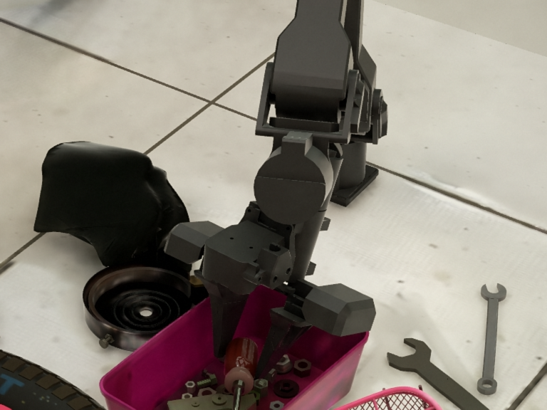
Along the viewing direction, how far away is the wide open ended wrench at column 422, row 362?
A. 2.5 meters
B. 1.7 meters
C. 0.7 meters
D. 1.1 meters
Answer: B
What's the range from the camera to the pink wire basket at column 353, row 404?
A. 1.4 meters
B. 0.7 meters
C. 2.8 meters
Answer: A
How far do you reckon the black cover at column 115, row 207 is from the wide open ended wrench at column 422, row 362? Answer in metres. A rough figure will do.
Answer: 0.3 meters
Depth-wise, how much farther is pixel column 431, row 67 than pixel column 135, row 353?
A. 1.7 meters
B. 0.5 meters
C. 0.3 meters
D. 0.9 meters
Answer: B
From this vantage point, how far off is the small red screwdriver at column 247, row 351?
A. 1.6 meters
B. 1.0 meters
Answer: A
